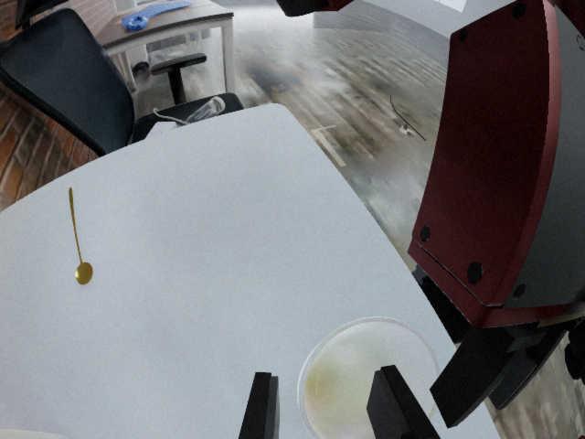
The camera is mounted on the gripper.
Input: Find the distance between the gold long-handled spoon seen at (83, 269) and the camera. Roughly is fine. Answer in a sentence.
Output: The gold long-handled spoon seen at (83, 269) is at a depth of 0.22 metres.
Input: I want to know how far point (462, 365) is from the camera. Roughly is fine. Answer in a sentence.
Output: In this image, the depth of point (462, 365) is roughly 0.09 metres.
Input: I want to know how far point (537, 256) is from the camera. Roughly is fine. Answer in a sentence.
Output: From the viewpoint of this photo, point (537, 256) is 0.04 metres away.
